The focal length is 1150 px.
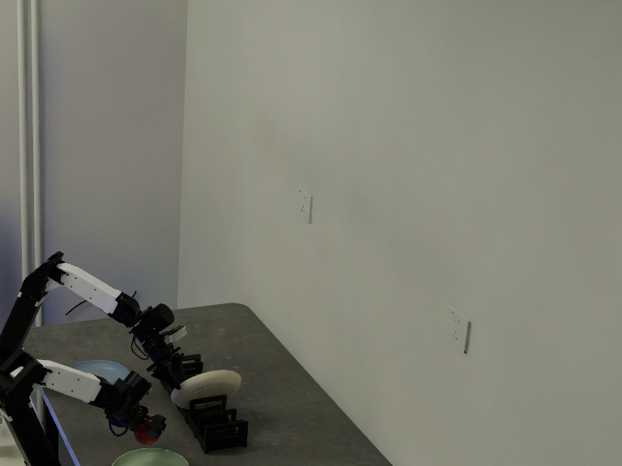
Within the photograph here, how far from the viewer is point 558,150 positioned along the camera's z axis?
2271 mm

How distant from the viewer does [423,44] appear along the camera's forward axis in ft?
8.842

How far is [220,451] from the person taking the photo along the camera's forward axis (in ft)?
9.922

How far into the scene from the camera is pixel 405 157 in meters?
2.820

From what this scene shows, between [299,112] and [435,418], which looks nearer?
[435,418]

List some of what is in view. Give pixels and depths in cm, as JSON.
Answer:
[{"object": "white plate", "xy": [210, 383], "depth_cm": 305.7}, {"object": "black plate rack", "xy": [202, 425], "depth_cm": 305.7}]

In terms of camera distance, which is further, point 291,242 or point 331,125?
point 291,242

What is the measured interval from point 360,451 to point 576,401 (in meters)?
0.909

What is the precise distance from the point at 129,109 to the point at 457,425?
6.550ft

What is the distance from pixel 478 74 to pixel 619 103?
465 millimetres

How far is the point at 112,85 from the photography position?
411.8cm

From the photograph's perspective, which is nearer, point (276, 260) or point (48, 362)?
point (48, 362)

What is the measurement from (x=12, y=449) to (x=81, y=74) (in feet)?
5.153

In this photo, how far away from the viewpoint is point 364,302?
3090 millimetres

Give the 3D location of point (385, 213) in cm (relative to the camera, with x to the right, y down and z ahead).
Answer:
(19.0, -4.9, 294.1)

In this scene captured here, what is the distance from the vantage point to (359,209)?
10.067ft

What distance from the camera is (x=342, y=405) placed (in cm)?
327.9

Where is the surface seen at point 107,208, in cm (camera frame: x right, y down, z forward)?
(-76.0, -9.2, 428.6)
